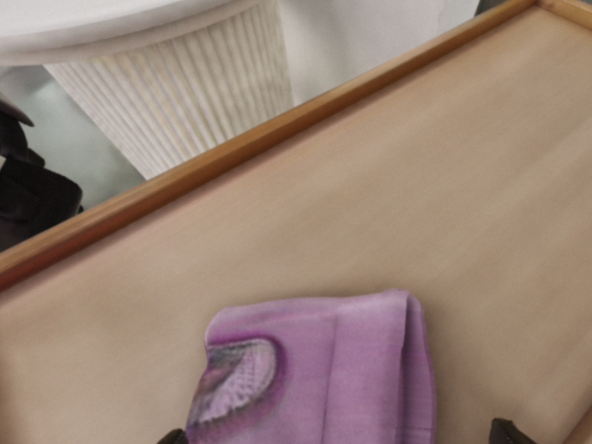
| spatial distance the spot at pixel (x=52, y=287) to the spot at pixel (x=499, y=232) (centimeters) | 30.9 |
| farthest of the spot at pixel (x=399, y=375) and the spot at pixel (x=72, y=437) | spot at pixel (x=72, y=437) |
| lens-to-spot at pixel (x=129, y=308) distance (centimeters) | 19.2 |
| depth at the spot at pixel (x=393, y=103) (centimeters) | 25.7 |
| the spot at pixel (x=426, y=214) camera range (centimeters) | 19.5 |
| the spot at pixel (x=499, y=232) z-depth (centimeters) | 18.0 |
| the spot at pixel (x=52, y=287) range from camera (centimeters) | 20.6 |
